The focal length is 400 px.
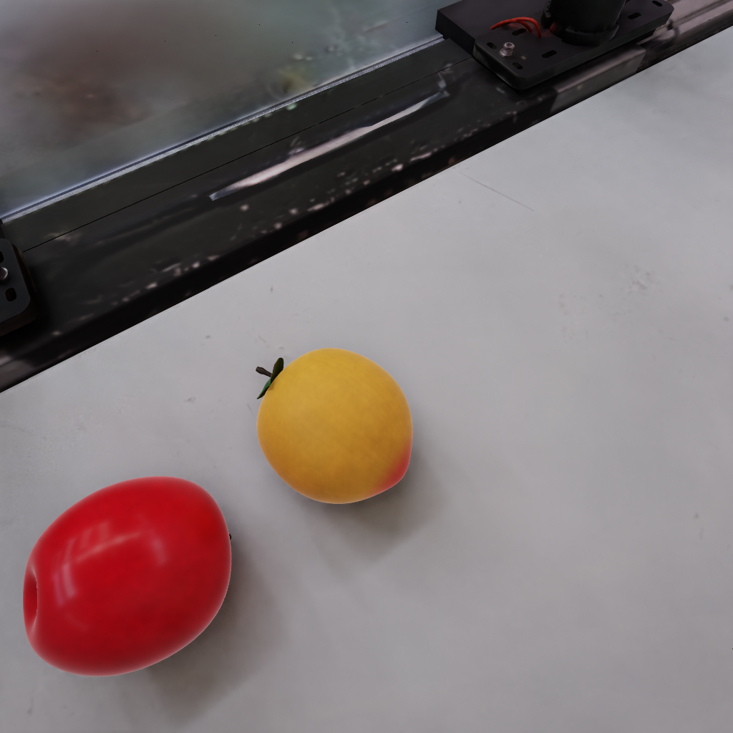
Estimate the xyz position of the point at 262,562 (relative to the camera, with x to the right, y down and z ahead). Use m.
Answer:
(-0.056, 0.106, 0.214)

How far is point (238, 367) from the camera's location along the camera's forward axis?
0.259 meters

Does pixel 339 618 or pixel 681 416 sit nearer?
pixel 339 618

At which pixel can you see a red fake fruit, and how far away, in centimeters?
[151, 531], 15.5 centimeters

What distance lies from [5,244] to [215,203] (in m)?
0.142

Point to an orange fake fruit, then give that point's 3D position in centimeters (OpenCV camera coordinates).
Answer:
[340, 457], at (-1.1, 3.9, 16.9)

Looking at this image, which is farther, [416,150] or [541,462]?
[416,150]

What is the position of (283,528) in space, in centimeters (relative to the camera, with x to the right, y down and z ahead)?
(-4.6, 9.0, 22.0)

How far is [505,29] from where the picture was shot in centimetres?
36.8

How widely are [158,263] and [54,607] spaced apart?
223 millimetres

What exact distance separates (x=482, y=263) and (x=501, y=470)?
0.487 ft

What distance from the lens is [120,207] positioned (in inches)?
12.17

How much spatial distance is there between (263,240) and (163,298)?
84 millimetres

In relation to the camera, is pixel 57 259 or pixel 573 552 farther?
pixel 57 259

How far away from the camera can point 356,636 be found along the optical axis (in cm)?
20.0

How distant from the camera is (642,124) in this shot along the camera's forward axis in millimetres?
349

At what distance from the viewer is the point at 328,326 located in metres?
0.271

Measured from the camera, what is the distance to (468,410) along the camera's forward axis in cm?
24.7

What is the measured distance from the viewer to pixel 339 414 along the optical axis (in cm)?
16.9
